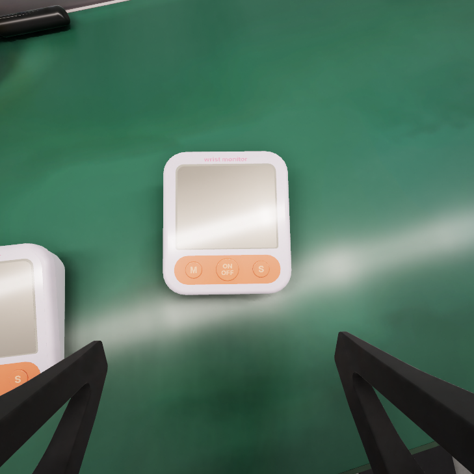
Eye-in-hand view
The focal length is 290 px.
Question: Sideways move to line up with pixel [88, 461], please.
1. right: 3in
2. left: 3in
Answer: 2.

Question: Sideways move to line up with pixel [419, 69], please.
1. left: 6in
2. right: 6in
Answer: 2.

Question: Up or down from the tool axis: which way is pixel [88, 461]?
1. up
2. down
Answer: 2.

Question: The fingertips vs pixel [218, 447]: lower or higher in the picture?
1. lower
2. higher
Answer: 2.

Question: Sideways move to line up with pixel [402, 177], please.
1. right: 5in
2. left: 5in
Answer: 1.

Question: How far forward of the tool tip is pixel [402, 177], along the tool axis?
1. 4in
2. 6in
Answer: 1.

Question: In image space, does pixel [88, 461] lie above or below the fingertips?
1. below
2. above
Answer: 1.

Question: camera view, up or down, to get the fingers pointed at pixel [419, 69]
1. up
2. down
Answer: 1.

